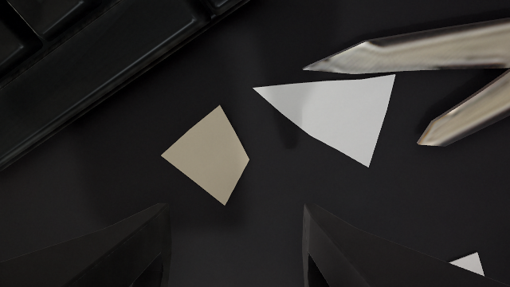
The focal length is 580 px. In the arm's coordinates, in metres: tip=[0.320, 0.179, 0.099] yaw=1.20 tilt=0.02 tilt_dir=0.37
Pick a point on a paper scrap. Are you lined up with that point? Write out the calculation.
Paper scrap: pixel (329, 117)
Where the gripper would land: (237, 183)
Gap right in the picture: about 0.026 m
Gap up in the picture: about 0.022 m
Picture right, in the arm's axes = (cos(yaw), sin(yaw)) = (cos(1.20), sin(1.20)) = (0.362, 0.932)
Picture up, in the arm's axes = (-sin(yaw), cos(yaw)) = (-0.932, 0.362)
Move = gap right * picture right + gap up * picture up = 0.026 * (0.362, 0.932) + 0.022 * (-0.932, 0.362) = (-0.011, 0.032) m
New position = tip + move = (0.320, 0.179) + (-0.011, 0.032) = (0.309, 0.211) m
Distance to move = sqrt((-0.011)^2 + 0.032^2) = 0.034 m
Lined up (within 0.02 m)? 0.034 >= 0.02, so no
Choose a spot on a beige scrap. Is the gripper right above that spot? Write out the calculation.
Beige scrap: pixel (212, 137)
Where the gripper would land: (237, 183)
Gap right in the picture: about -0.007 m
Gap up in the picture: about 0.015 m
Picture right, in the arm's axes = (cos(yaw), sin(yaw)) = (cos(1.20), sin(1.20)) = (0.362, 0.932)
Picture up, in the arm's axes = (-sin(yaw), cos(yaw)) = (-0.932, 0.362)
Move = gap right * picture right + gap up * picture up = -0.007 * (0.362, 0.932) + 0.015 * (-0.932, 0.362) = (-0.017, -0.001) m
New position = tip + move = (0.320, 0.179) + (-0.017, -0.001) = (0.303, 0.178) m
Distance to move = sqrt((-0.017)^2 + (-0.001)^2) = 0.017 m
Lined up (within 0.02 m)? 0.017 < 0.02, so yes
